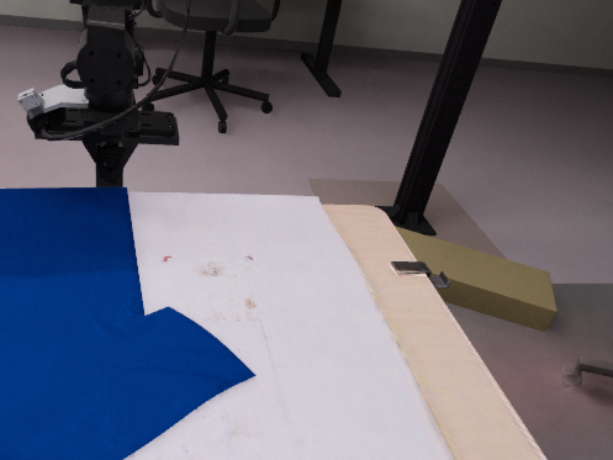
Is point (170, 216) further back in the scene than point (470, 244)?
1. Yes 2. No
2. No
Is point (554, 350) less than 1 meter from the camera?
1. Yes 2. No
2. No
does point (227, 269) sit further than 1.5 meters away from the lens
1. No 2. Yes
1. No
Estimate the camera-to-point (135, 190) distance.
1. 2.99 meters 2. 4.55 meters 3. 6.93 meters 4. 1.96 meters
4. 1.96 meters
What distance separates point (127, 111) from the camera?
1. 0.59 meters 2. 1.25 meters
1. 0.59 meters
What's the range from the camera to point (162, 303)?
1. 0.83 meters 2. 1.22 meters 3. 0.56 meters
3. 0.56 meters
